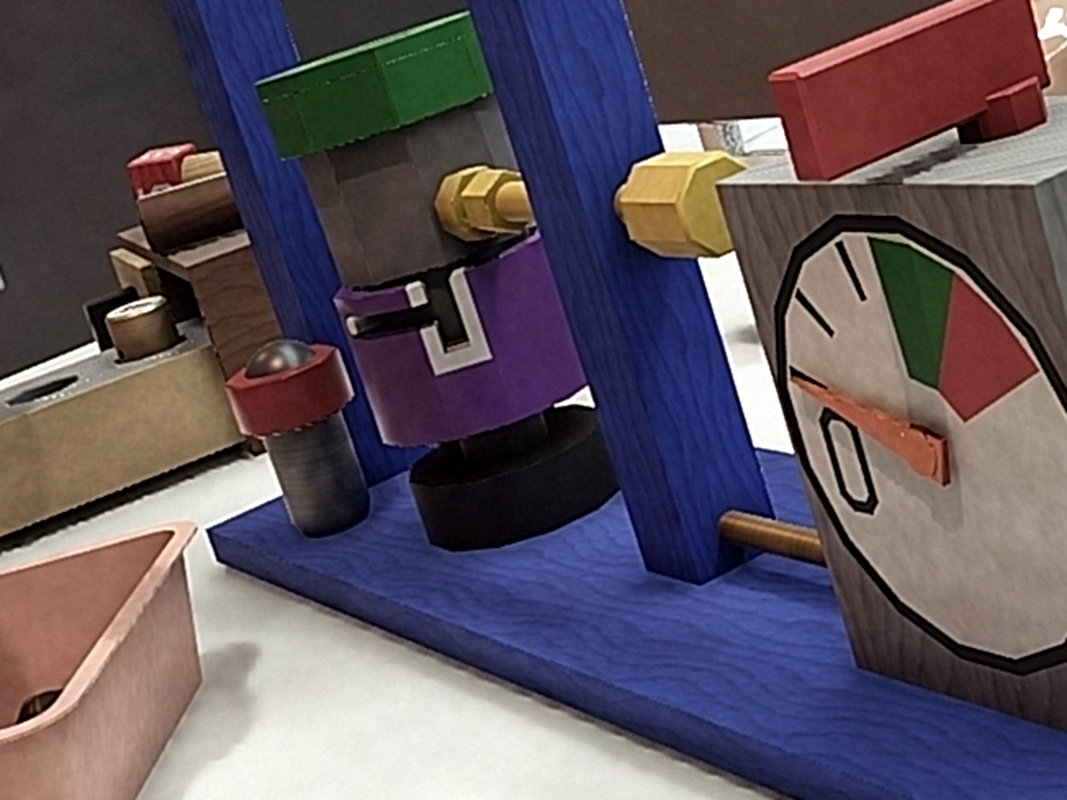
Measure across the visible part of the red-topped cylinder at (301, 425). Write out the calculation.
Real size ≈ 6.1 cm
Edges: (271, 341), (340, 531)
Apparent size = sqrt((340 - 271)^2 + (531 - 341)^2) = 202 px
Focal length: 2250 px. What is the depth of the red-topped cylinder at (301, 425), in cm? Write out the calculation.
Depth = focal length * real size / apparent size = 2250 * 6.1 / 202 = 67.9 cm
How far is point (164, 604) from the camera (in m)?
0.601
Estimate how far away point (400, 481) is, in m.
0.716
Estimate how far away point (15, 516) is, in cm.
83.7
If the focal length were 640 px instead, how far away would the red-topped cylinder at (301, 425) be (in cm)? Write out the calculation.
Depth = focal length * real size / apparent size = 640 * 6.1 / 202 = 19.3 cm
